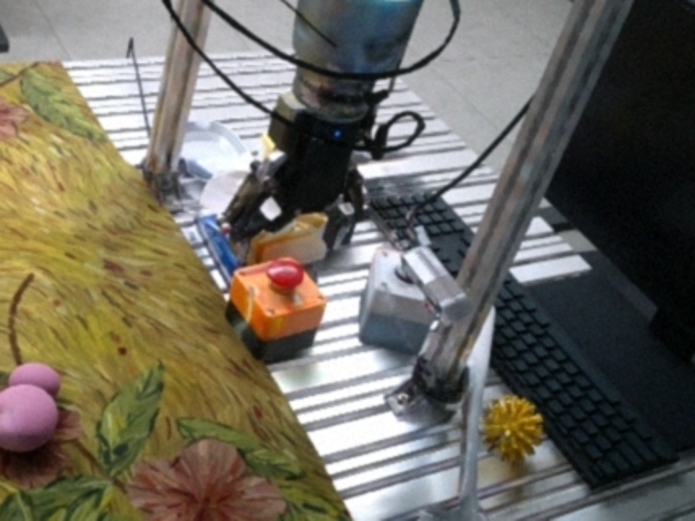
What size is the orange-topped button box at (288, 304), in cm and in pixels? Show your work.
True span ~ 10.7 cm
Opposite edges: (227, 322), (322, 294)
Apparent span = sqrt((322 - 227)**2 + (322 - 294)**2) = 99 px
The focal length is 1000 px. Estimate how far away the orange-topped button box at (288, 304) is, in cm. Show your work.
Depth = focal length * true span / apparent span = 1000 * 10.7 / 99 = 108.1 cm
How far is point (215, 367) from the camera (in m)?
1.009
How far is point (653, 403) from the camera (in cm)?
108.0
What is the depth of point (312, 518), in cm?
88.5
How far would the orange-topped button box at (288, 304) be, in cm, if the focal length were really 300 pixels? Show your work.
Depth = focal length * true span / apparent span = 300 * 10.7 / 99 = 32.4 cm
